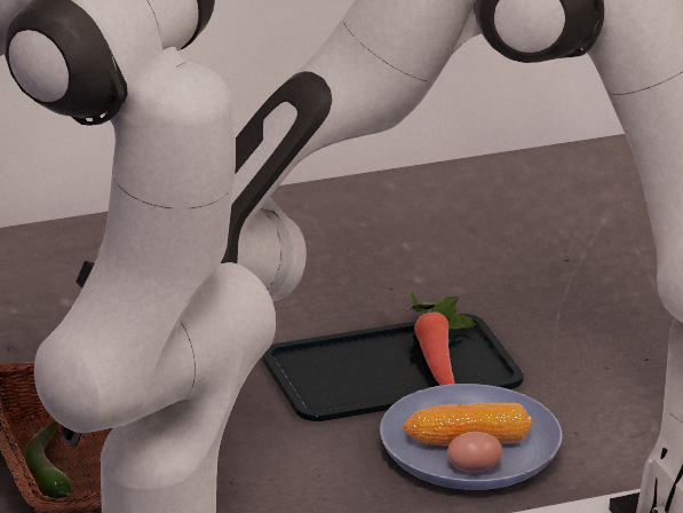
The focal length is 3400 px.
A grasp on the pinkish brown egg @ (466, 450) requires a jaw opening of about 0.06 metres.
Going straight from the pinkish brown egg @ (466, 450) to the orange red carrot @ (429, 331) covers 0.26 metres.
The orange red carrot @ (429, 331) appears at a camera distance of 3.84 metres.
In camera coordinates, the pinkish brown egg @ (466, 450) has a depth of 3.62 metres.
